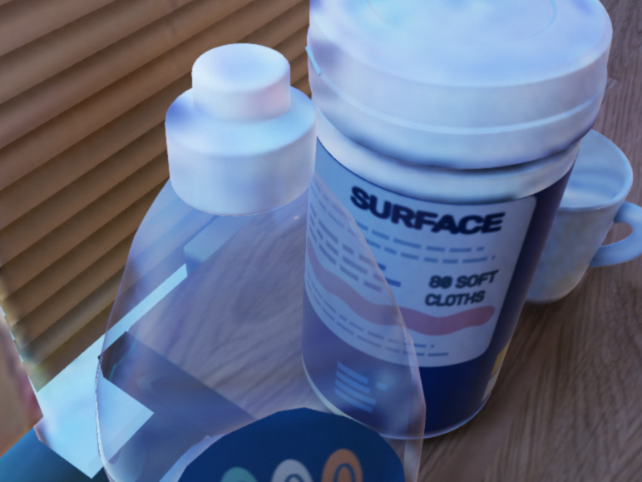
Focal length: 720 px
camera depth of the spot at column 501, row 295 (mm) ... 287
the spot at column 213, row 151 distance from lens (mm) ... 130
the spot at column 349, row 481 to the spot at column 520, row 210 straight line (mm) ... 109
